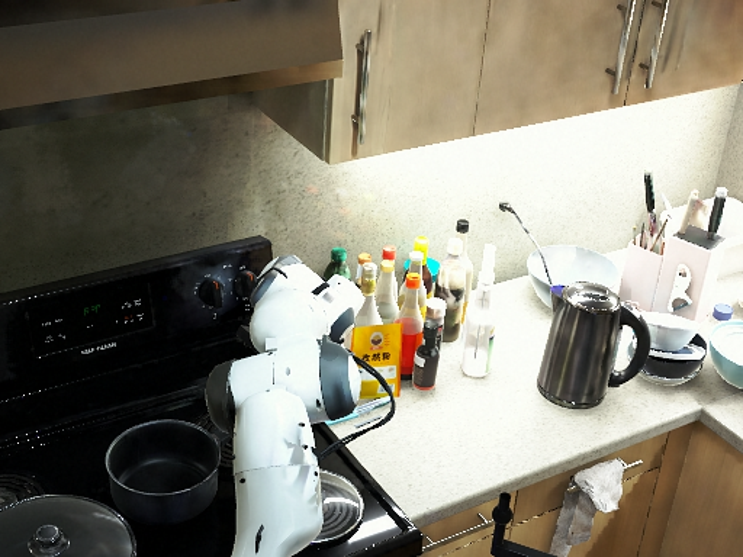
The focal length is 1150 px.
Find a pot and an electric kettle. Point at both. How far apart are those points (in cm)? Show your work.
Pot: pixel (169, 485), depth: about 203.7 cm
Electric kettle: pixel (581, 351), depth: about 236.0 cm
Gap in the image plane: about 81.6 cm
Depth gap = 236.0 - 203.7 = 32.3 cm
Distance = sqrt(gap in the image plane^2 + depth gap^2) = sqrt(81.6^2 + 32.3^2) = 87.8 cm
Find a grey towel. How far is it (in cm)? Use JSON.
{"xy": [572, 521], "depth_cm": 239.4}
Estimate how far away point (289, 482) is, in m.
1.453
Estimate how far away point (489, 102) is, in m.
2.144
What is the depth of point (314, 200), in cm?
241.8
